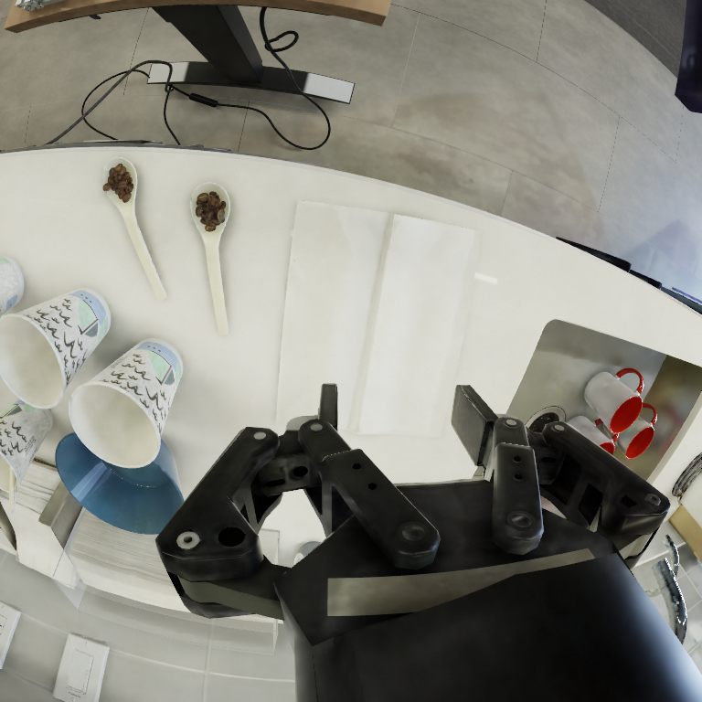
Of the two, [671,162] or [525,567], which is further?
[671,162]

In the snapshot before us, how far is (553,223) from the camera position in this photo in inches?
46.27

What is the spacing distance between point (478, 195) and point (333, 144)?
52.0cm

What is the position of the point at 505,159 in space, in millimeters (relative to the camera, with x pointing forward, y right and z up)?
(1059, 543, 671)

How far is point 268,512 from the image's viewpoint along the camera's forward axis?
0.358 feet

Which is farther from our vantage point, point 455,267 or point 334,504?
point 455,267

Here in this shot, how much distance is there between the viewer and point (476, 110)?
3.201 feet

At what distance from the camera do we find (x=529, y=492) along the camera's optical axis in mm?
79

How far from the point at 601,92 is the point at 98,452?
180.3cm

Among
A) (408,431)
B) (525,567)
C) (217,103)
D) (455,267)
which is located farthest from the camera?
(217,103)

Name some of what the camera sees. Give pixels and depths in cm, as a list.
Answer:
- white napkin (366,336): 35.5 cm
- white mug (621,414): 60.2 cm
- metal napkin holder (64,518): 34.2 cm
- paper cup (117,422): 29.2 cm

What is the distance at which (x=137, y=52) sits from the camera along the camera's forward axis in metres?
0.755

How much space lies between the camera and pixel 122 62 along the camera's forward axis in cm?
76.0

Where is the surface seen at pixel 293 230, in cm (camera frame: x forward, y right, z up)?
(30.3, -5.0, 10.6)

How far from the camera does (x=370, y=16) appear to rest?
31.5cm

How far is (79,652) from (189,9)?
96.1 centimetres

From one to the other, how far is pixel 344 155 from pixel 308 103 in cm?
20.9

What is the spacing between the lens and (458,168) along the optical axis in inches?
42.02
